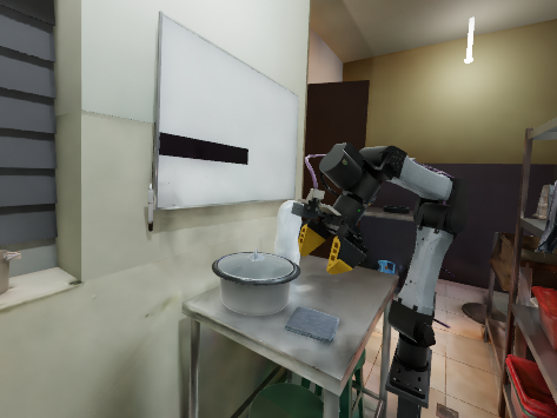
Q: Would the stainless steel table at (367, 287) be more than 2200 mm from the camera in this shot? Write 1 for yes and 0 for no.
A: 0
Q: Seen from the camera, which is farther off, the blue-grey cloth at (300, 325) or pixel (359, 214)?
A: The blue-grey cloth at (300, 325) is the farther one.
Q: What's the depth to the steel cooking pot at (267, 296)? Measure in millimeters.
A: Somewhere near 862 mm.
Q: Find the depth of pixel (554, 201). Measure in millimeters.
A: That's 905 mm.
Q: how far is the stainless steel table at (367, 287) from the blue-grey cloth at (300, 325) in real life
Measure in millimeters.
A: About 443 mm, straight-line.
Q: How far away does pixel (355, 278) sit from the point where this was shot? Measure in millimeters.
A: Maybe 1245 mm.
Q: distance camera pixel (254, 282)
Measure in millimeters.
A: Its depth is about 827 mm.
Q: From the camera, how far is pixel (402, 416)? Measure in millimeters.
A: 716 mm, roughly.
